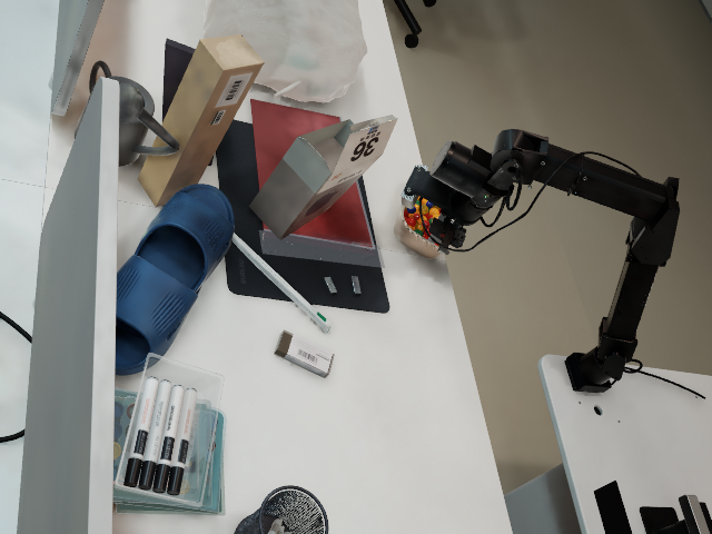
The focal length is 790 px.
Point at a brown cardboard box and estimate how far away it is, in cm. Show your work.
Location: (190, 117)
Opposite edges: (170, 105), (224, 135)
Apparent size = √((224 - 170)² + (135 - 105)²) = 62 px
Real size ≈ 8.9 cm
Distance = focal length · real size / apparent size = 790 · 8.9 / 62 = 113.4 cm
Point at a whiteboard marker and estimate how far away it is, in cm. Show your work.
Location: (189, 393)
Opposite edges: (177, 466), (192, 388)
Apparent size = √((192 - 177)² + (466 - 388)²) = 79 px
Real size ≈ 10.2 cm
Distance = focal length · real size / apparent size = 790 · 10.2 / 79 = 102.0 cm
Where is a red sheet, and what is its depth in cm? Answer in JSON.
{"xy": [336, 224], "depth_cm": 138.8}
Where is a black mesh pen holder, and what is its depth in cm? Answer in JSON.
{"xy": [259, 523], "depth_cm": 92.5}
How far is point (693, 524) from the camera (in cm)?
126.3
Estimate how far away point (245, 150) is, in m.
1.380
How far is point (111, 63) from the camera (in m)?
1.343
